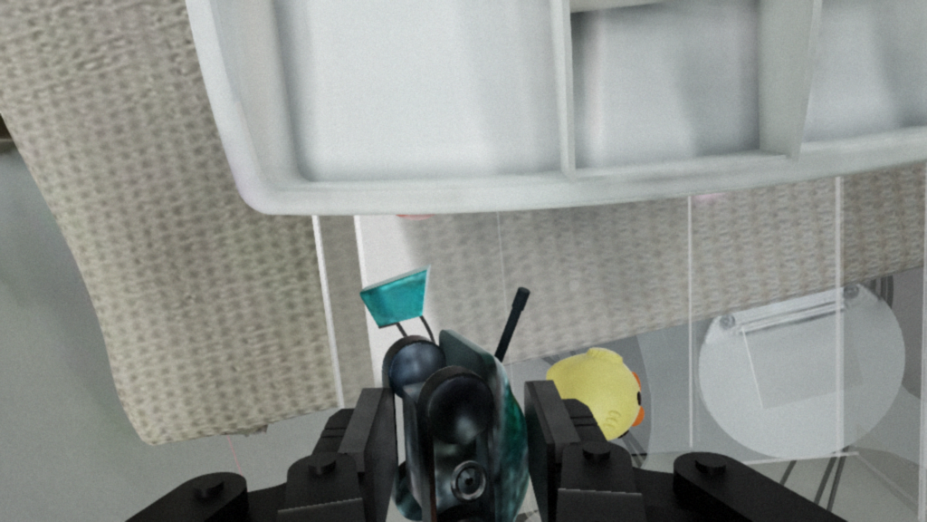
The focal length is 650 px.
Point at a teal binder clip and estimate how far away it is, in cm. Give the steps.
Pixel: (403, 298)
Endpoints: (366, 307), (425, 304)
Span in pixels = √((425 − 366)² + (307 − 304)²) = 59 px
Real span ≈ 2.4 cm
Depth = focal length × real span / span in pixels = 650 × 2.4 / 59 = 26.4 cm
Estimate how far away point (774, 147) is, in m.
0.181
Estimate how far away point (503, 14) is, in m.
0.189
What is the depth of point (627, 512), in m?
0.089
